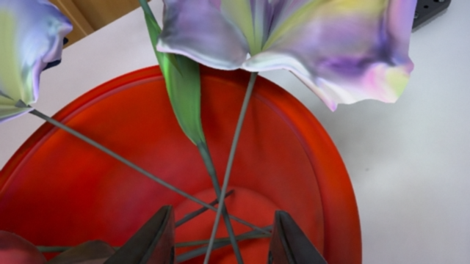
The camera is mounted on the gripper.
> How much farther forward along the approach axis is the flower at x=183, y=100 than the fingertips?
In the gripper's forward direction, the gap from the tips to the flower at x=183, y=100 measures 9.7 cm.
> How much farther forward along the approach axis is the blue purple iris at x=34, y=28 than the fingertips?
In the gripper's forward direction, the gap from the tips to the blue purple iris at x=34, y=28 measures 11.6 cm.
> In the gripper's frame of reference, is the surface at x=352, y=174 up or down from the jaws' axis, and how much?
The TCP, moving up or down in gripper coordinates to center on the surface at x=352, y=174, needs to go 10.4 cm down.
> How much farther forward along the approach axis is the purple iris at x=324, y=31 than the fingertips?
In the gripper's forward direction, the gap from the tips to the purple iris at x=324, y=31 measures 6.1 cm.
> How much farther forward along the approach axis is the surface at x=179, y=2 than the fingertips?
In the gripper's forward direction, the gap from the tips to the surface at x=179, y=2 measures 9.4 cm.
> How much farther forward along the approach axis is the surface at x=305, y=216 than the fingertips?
In the gripper's forward direction, the gap from the tips to the surface at x=305, y=216 measures 6.7 cm.
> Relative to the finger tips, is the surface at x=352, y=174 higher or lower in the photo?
In the photo, the surface at x=352, y=174 appears higher than the finger tips.
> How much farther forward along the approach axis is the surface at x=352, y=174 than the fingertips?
In the gripper's forward direction, the gap from the tips to the surface at x=352, y=174 measures 16.2 cm.
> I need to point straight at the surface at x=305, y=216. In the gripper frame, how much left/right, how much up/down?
To center the surface at x=305, y=216 on the tool axis, the gripper moves 4.8 cm right and 6.4 cm down.
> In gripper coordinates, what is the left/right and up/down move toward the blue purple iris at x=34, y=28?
To center the blue purple iris at x=34, y=28 on the tool axis, the gripper moves 11.6 cm left and 3.9 cm up.
